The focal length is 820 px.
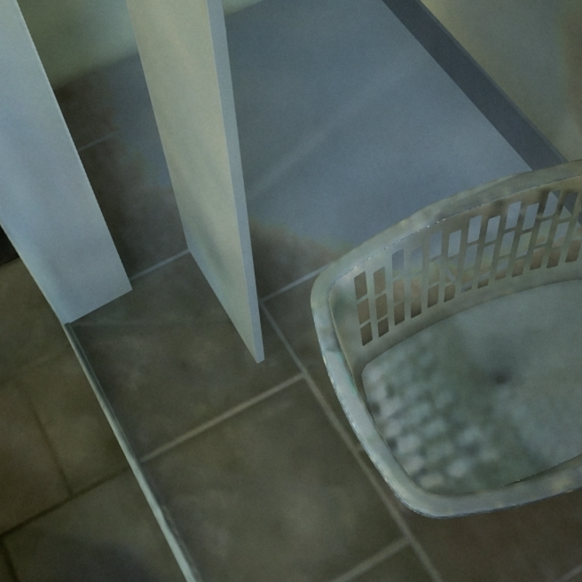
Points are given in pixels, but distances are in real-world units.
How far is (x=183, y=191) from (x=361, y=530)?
1.869 ft

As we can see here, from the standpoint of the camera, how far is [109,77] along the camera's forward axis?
1652 millimetres

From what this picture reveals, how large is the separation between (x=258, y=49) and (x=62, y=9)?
39.7 cm

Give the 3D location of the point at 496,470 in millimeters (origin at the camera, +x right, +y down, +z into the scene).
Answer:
(314, 275, 1268)

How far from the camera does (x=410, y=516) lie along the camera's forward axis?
124.2 centimetres

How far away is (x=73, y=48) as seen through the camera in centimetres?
158.0

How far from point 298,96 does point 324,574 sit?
0.899m

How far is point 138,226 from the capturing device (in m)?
1.488

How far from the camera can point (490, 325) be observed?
138.1 cm

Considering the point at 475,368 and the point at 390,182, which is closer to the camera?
the point at 475,368

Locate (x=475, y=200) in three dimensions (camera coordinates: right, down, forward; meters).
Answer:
(0.265, -0.130, 1.191)

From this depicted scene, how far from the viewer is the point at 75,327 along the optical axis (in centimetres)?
139.6

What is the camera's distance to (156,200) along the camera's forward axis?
1514mm

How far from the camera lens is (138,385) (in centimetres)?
134.6

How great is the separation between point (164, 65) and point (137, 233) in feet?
1.929

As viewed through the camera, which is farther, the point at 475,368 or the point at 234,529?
the point at 475,368

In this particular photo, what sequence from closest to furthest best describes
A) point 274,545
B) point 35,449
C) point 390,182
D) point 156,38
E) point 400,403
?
point 156,38 → point 274,545 → point 400,403 → point 390,182 → point 35,449
